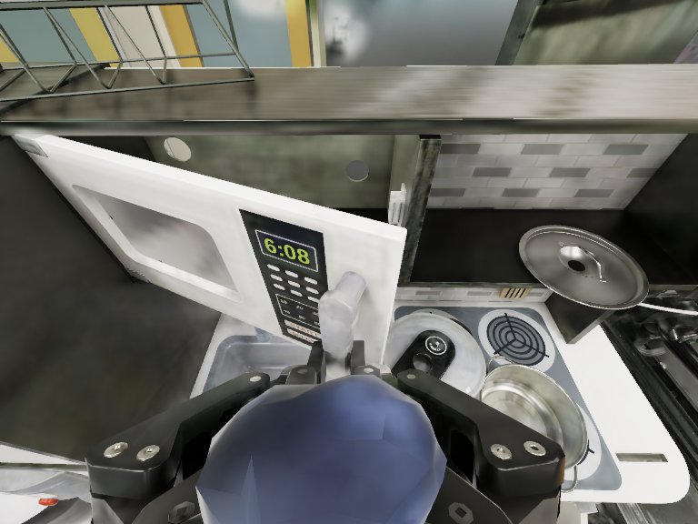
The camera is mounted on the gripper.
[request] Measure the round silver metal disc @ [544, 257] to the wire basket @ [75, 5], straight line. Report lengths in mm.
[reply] It's about 451 millimetres.
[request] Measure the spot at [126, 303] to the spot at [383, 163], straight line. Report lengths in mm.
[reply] It's about 316 millimetres.
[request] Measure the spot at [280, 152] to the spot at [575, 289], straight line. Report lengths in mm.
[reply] It's about 341 millimetres.
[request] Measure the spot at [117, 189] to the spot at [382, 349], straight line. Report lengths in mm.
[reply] It's about 203 millimetres.
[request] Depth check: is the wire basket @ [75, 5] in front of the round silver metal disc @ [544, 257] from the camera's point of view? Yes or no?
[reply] yes
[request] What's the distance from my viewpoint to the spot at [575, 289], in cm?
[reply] About 28.5 centimetres from the camera.
